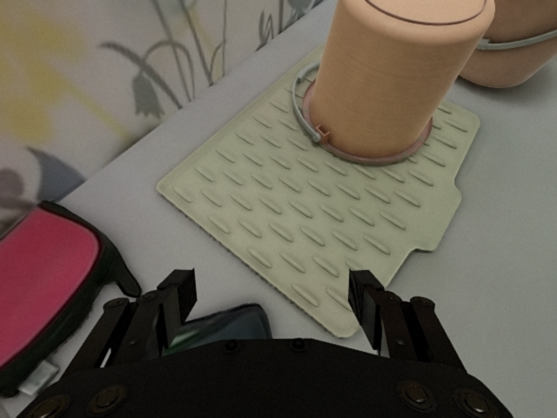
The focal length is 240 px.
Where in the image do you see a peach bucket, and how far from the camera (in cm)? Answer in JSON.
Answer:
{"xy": [381, 111], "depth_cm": 27.7}

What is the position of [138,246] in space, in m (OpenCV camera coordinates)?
(-0.169, 0.045, 0.296)

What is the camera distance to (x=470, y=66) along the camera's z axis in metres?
0.397

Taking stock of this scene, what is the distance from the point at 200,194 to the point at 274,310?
17.1 cm

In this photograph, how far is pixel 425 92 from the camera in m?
0.257

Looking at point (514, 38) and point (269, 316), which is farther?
point (514, 38)

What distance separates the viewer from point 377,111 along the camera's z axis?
27.8 centimetres

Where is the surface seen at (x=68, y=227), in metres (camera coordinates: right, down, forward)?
(-0.238, 0.021, 0.277)

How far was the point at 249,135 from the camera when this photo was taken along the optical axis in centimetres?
36.2

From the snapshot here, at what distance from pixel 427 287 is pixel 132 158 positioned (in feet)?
1.364

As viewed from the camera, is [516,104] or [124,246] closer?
[124,246]

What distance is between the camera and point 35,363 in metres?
0.239

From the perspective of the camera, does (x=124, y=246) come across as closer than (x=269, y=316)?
No

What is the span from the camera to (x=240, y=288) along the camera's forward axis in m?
0.277

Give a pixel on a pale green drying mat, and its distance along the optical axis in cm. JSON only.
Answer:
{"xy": [285, 183], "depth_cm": 32.7}

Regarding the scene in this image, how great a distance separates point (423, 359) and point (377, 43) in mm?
254

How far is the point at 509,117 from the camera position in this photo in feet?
1.271

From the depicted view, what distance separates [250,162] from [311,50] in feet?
0.883

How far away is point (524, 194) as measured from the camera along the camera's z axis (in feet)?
1.085
